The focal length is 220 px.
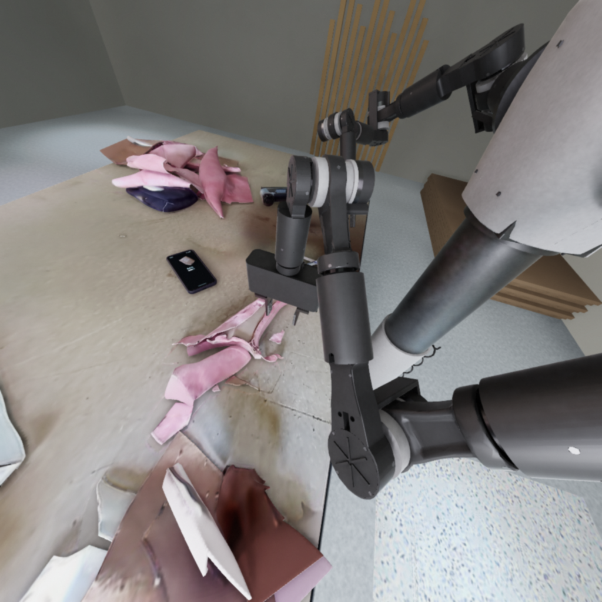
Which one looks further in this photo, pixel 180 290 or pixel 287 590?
pixel 180 290

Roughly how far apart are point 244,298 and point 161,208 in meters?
0.52

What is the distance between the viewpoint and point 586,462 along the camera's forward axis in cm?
14.9

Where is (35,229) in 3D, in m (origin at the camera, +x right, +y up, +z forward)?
(-0.809, 0.218, 0.669)

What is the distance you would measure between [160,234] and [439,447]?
34.93 inches

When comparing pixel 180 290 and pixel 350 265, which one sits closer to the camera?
pixel 350 265

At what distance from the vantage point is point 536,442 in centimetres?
16.5

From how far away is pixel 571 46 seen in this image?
0.29m

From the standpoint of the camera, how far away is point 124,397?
16.66 inches

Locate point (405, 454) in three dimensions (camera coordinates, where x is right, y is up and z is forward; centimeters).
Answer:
(12.2, -17.9, 25.6)

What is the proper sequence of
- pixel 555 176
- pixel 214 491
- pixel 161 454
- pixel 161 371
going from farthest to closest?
pixel 161 371 > pixel 161 454 > pixel 214 491 > pixel 555 176

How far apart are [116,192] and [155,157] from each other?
24.1cm

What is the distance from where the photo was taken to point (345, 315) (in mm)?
245

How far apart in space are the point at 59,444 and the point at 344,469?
18.48 inches

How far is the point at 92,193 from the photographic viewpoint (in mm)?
831

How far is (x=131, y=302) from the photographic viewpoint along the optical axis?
55.7cm

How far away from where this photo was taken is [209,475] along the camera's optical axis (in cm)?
36.6
